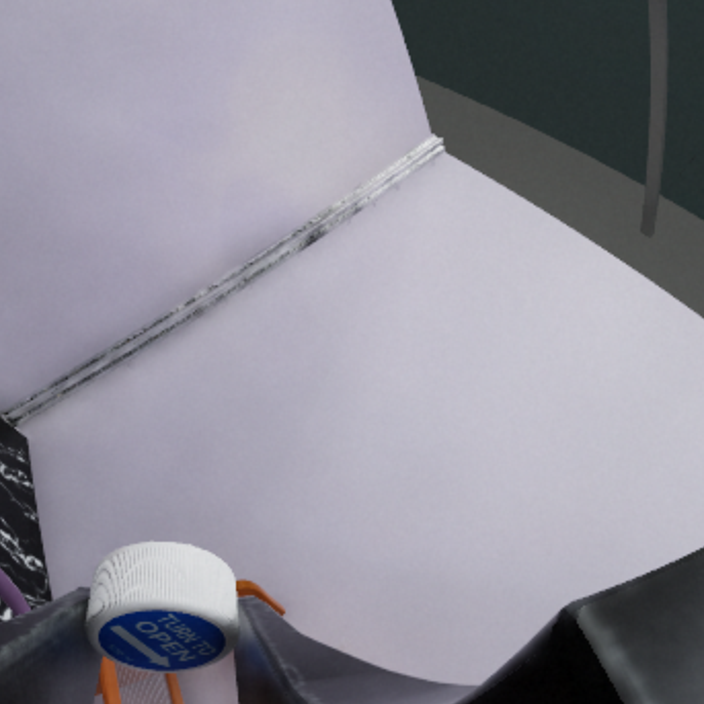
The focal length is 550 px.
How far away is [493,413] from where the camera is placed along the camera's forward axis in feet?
2.29

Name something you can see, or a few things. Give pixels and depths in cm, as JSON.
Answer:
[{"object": "white bottle cap", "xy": [159, 592], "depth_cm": 9.2}]

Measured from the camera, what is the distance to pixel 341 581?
24.69 inches

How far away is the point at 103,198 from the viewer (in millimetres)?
731

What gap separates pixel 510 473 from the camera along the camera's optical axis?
64.9 cm

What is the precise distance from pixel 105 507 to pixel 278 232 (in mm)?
541

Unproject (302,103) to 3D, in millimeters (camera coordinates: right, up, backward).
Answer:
(-68, 388, -808)

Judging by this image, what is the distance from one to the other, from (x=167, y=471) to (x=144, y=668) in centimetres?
71.5

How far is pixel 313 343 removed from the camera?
841 millimetres

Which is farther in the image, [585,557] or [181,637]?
[585,557]

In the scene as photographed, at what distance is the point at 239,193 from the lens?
0.85 metres

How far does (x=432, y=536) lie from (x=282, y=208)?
584 mm

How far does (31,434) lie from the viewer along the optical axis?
873 mm

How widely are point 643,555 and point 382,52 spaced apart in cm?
81.8

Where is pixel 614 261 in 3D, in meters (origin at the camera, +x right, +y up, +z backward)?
(0.392, 0.105, -0.758)

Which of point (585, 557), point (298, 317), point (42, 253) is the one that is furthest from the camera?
point (298, 317)

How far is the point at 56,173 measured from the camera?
0.67 metres

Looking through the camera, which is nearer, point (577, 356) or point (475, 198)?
point (577, 356)
